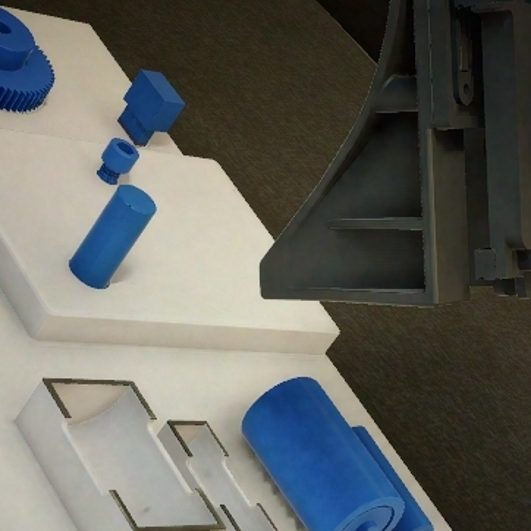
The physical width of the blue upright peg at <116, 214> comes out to 1.6 centimetres.
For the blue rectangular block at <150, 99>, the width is 2.4 centimetres.
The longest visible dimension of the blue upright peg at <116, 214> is 3.9 centimetres.
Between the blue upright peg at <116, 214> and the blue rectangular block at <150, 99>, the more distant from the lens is the blue rectangular block.
